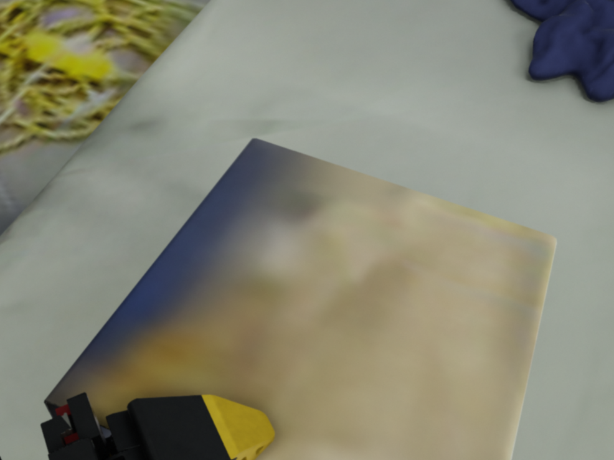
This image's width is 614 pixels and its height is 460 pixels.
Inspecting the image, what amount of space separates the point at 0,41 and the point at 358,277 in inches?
52.13

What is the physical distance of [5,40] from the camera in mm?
1483

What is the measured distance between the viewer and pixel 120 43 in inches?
58.36

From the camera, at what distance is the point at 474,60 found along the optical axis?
2.557ft

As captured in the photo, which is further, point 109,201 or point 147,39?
point 147,39

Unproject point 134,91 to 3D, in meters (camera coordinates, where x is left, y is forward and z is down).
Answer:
(0.184, 0.748, -0.147)

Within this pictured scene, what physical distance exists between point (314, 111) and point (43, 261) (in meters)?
0.301

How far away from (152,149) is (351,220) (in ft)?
1.006

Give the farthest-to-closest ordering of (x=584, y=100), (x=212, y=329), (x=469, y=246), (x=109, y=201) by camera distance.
(x=584, y=100) → (x=109, y=201) → (x=469, y=246) → (x=212, y=329)

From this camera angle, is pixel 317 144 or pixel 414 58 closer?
pixel 317 144

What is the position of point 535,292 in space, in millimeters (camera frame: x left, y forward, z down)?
(-138, 425, 38)

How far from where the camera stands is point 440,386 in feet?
1.243

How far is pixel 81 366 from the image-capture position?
1.230ft

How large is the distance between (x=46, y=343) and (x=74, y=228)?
0.116m

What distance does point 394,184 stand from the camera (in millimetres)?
480

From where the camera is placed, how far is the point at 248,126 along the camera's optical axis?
0.710 meters

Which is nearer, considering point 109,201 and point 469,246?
point 469,246

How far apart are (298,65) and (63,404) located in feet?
1.640

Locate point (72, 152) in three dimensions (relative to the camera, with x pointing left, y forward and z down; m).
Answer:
(0.432, 1.297, -0.142)

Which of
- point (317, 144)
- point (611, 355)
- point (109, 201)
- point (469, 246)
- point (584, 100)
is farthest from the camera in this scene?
point (584, 100)

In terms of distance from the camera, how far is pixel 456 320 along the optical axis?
0.408 m

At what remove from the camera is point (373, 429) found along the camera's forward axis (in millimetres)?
360

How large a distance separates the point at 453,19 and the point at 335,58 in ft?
0.515
